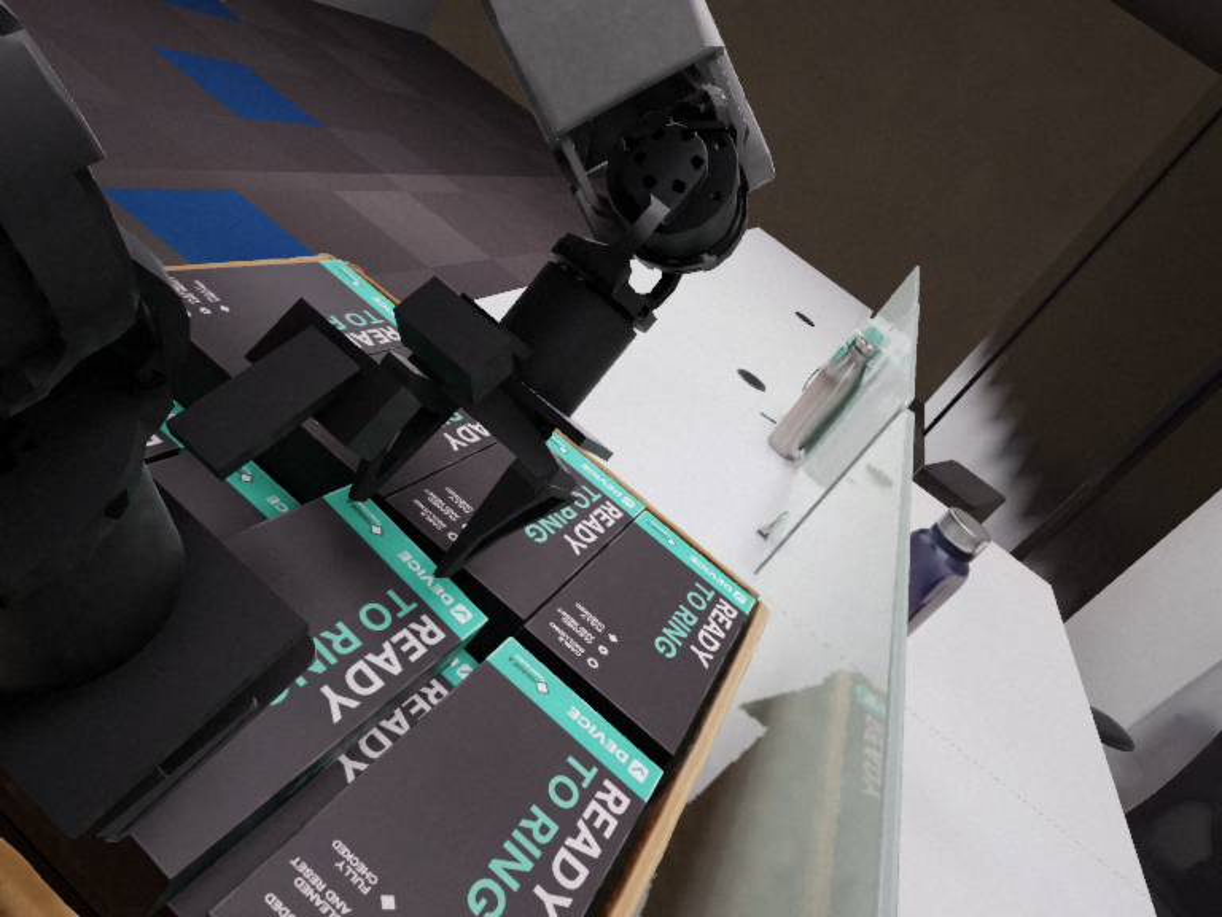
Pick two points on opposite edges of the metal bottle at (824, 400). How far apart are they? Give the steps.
Real size ~ 25.5 cm
Edge pixels: (780, 456), (872, 342)
Apparent size = sqrt((872 - 780)**2 + (456 - 342)**2) = 146 px
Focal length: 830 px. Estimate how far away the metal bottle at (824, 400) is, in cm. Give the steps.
Depth = focal length * real size / apparent size = 830 * 25.5 / 146 = 145.0 cm
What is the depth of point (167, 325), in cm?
15.2
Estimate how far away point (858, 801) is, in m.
0.350
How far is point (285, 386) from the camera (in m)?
0.229
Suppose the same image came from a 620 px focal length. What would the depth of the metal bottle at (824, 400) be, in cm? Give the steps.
Depth = focal length * real size / apparent size = 620 * 25.5 / 146 = 108.3 cm
